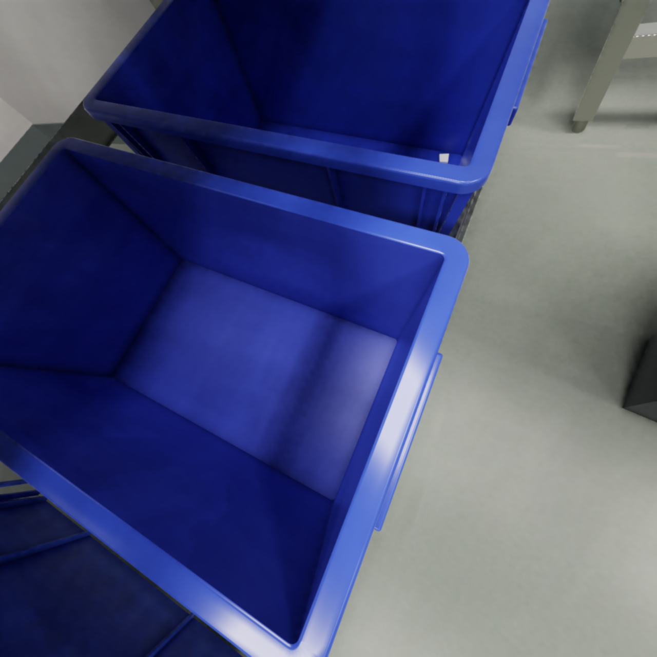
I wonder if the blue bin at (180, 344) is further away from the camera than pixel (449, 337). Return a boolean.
false

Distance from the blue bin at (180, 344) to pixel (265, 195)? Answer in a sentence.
The segment joining pixel (265, 195) and the blue bin at (180, 344) has a length of 0.351 meters.

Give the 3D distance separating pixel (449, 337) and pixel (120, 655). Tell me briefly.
Going straight from pixel (449, 337) to pixel (120, 655) covers 0.672 meters.

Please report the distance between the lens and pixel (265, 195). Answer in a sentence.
The estimated depth of pixel (265, 195) from the camera is 0.290 meters.

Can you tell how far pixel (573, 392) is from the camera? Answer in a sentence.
Seen from the camera, pixel (573, 392) lies at a depth of 0.523 meters.

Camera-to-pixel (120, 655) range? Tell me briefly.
The image puts pixel (120, 655) at a depth of 0.308 meters.

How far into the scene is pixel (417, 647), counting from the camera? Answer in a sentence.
As far as I can tell, pixel (417, 647) is 0.469 meters from the camera.

